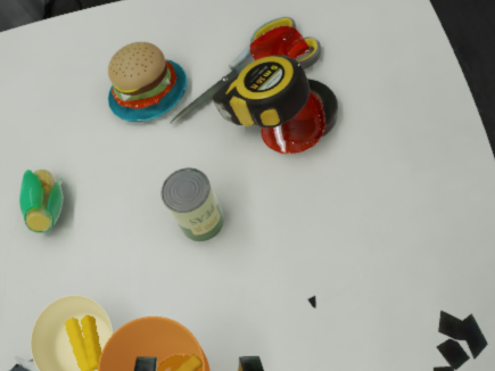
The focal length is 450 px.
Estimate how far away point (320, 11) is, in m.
0.538
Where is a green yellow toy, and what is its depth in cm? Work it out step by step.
Pixel: (48, 203)
Opposite edges: (19, 200), (62, 202)
Span in pixels = √((62 - 19)² + (202 - 200)²) = 43 px
Real span ≈ 4.6 cm
Distance from the camera = focal length · real span / span in pixels = 450 · 4.6 / 43 = 48.1 cm
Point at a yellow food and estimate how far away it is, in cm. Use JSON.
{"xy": [91, 330], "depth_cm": 37.8}
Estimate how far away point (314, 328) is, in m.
0.349
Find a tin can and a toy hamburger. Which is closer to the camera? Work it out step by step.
Tin can: pixel (184, 187), depth ≈ 38.3 cm
Toy hamburger: pixel (132, 74), depth ≈ 47.9 cm
Comparison: 38.3 < 47.9
Closer: tin can
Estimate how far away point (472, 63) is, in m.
1.317
